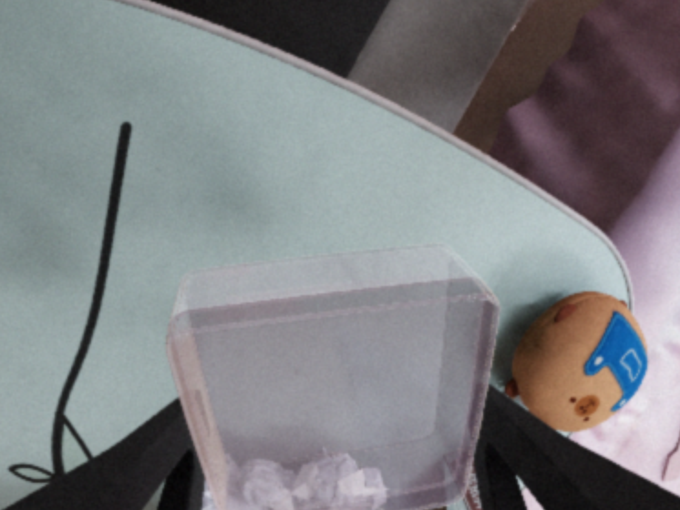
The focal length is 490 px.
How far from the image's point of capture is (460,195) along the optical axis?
0.15m

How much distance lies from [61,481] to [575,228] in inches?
6.57

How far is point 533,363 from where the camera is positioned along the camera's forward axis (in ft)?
0.50

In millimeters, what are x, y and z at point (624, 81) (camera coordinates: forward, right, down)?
(367, 245, -161)

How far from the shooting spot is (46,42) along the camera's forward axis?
4.35 inches

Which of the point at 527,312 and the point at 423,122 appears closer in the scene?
the point at 423,122

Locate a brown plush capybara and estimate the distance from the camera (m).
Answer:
[593, 363], 0.146 m

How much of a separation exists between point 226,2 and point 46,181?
0.35 metres

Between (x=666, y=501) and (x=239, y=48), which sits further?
(x=239, y=48)

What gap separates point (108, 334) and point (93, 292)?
0.051 feet

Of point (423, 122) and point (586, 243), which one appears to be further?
point (586, 243)

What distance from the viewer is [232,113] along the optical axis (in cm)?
12.9

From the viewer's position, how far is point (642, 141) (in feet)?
1.05

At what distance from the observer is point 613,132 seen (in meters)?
0.35

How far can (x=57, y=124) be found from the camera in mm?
120

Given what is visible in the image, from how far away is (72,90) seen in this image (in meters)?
0.12

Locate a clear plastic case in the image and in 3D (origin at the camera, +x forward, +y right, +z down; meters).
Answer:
[385,334], at (0.090, 0.008, 0.015)

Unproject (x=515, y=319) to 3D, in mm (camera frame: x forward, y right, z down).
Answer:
(172, 64, 23)

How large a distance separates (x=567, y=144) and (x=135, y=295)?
1.277ft
